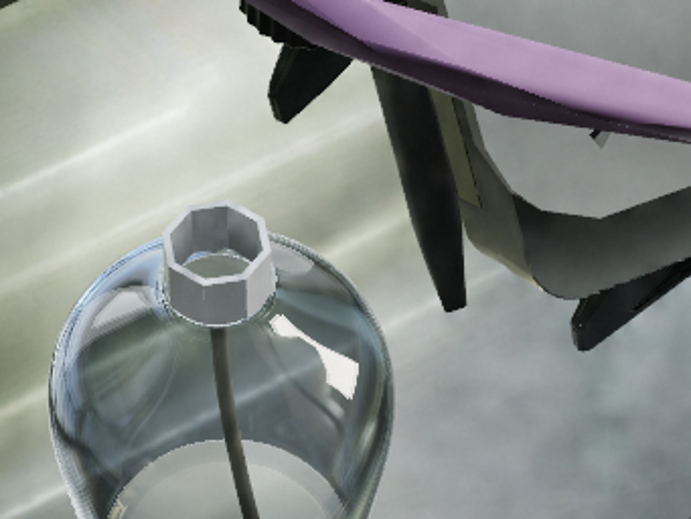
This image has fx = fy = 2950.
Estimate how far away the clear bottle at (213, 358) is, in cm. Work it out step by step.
Physical size ≈ 6.7 cm
Edges: (53, 358), (390, 358)
Apparent size = 390 − 53 = 337 px
Depth = focal length × physical size / apparent size = 2950 × 6.7 / 337 = 58.6 cm
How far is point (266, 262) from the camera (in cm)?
56.1
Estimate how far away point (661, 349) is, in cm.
68.5
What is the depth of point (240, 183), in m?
0.718
